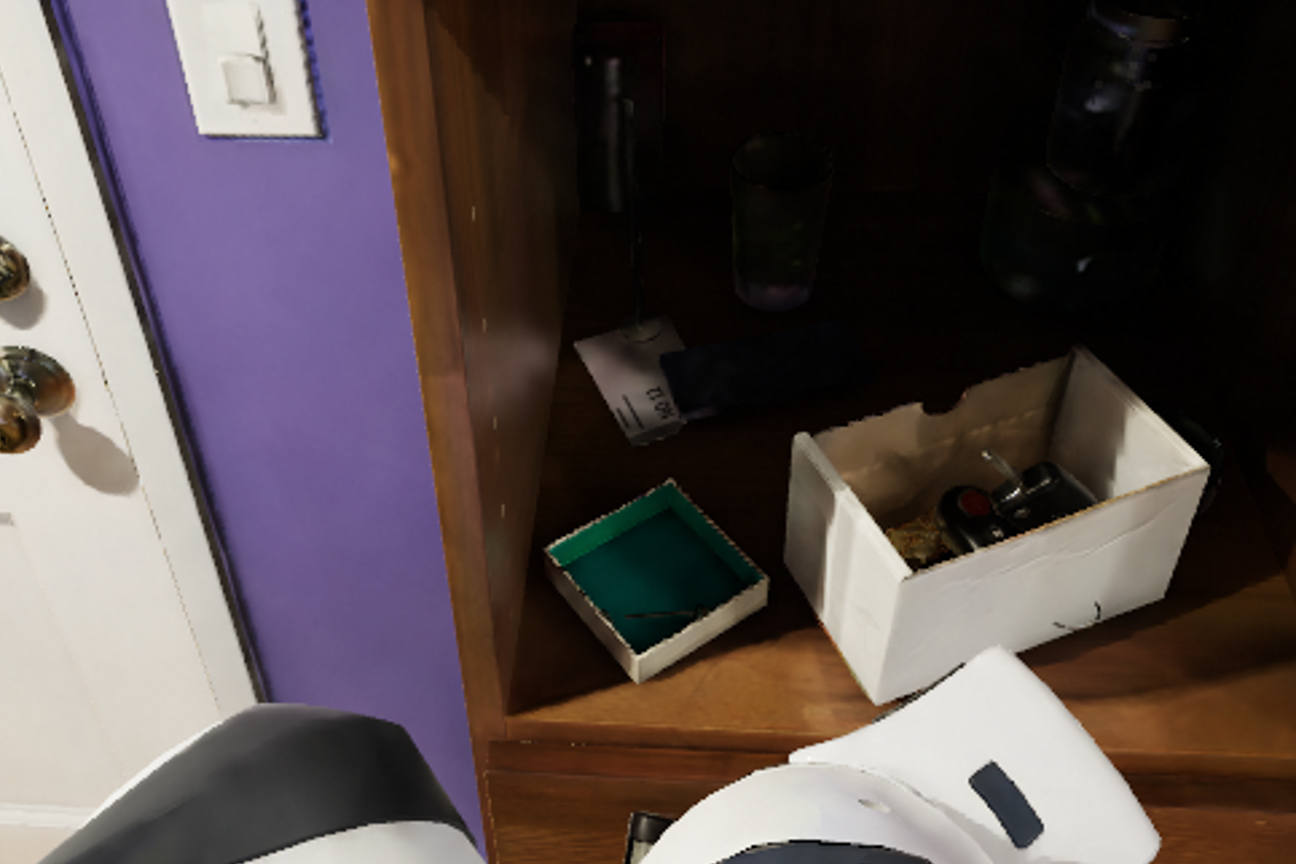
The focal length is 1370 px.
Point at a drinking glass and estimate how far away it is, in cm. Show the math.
Location: (760, 189)
Opposite edges: (782, 132), (782, 310)
Span in pixels = 310 - 132 = 178 px
Physical span ≈ 9.7 cm
Distance = focal length · physical span / span in pixels = 1370 · 9.7 / 178 = 74.7 cm
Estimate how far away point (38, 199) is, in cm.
92.5
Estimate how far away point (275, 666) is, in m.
1.240
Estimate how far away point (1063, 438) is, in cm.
62.5
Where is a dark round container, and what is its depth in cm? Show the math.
Location: (1063, 266)
Opposite edges: (987, 198), (1158, 267)
Span in pixels = √((1158 - 987)² + (267 - 198)²) = 184 px
Physical span ≈ 9.6 cm
Distance = focal length · physical span / span in pixels = 1370 · 9.6 / 184 = 71.5 cm
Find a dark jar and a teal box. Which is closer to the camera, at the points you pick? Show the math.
Dark jar: at (1139, 138), depth ≈ 68.6 cm
Teal box: at (677, 572), depth ≈ 61.3 cm
Compare the depths: 61.3 < 68.6
Closer: teal box
